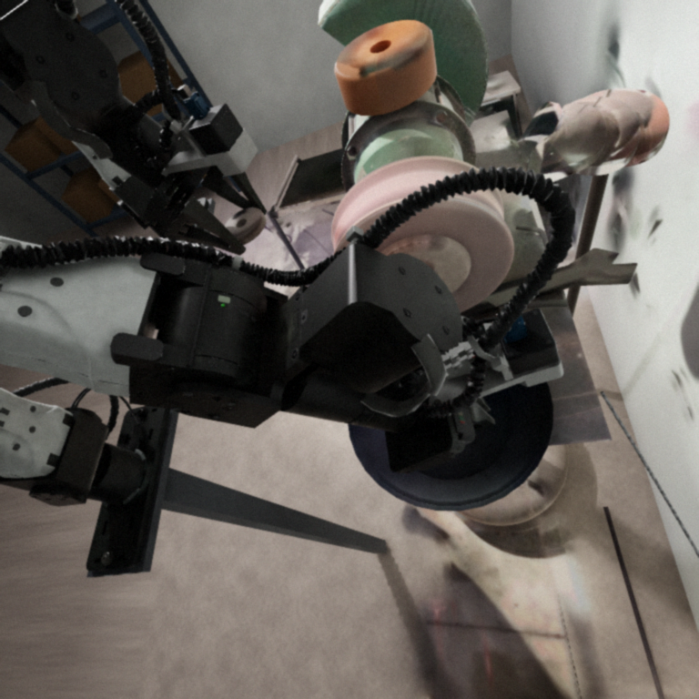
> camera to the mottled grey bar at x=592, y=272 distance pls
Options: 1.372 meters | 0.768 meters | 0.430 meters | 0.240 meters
0.430 meters
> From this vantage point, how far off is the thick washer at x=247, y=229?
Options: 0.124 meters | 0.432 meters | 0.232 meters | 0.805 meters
0.432 meters
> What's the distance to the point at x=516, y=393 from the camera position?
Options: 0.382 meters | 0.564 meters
0.382 meters
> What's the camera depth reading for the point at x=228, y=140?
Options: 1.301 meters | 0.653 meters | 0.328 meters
0.328 meters
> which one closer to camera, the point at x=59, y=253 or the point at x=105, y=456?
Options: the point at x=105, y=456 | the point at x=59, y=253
the point at x=59, y=253
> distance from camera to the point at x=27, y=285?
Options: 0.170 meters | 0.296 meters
0.170 meters
